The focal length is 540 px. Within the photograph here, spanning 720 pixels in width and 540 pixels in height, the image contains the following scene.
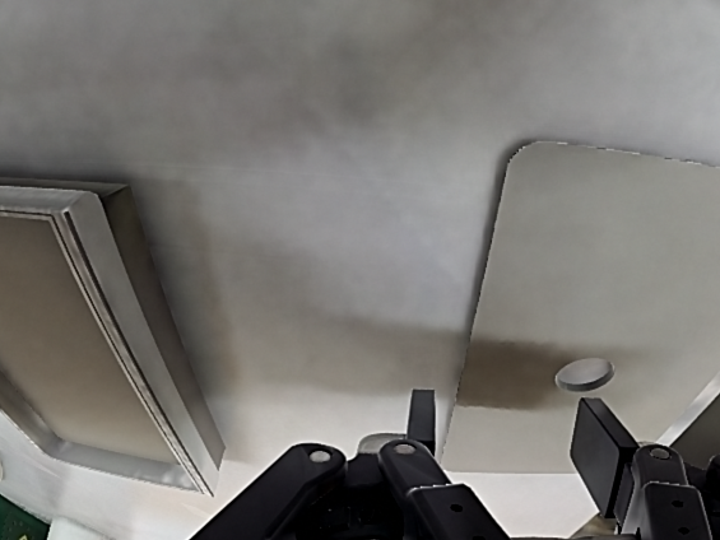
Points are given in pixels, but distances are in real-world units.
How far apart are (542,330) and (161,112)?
114mm

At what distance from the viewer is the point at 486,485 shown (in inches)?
9.72

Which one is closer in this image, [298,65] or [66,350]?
[298,65]

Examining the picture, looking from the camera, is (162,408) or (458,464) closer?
(162,408)

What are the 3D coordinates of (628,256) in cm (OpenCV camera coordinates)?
(6.5, -0.4, 12.0)

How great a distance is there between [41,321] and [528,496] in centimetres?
23.9

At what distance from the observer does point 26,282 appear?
143 millimetres

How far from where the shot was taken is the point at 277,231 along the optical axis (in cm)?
13.4

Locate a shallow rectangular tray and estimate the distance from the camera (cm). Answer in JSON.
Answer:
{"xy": [107, 367], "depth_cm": 17.3}

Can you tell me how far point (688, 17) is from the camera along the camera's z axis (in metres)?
0.079

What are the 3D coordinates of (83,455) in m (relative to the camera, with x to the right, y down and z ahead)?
(-0.141, 0.090, 0.236)

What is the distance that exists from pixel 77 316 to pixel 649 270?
165 mm

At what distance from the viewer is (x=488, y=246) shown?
129mm

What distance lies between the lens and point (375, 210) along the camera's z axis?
0.125 m

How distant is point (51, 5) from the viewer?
9.2cm

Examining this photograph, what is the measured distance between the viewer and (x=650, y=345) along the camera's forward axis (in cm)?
14.5

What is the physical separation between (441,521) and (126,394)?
14.7cm

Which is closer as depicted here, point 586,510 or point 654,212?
point 654,212
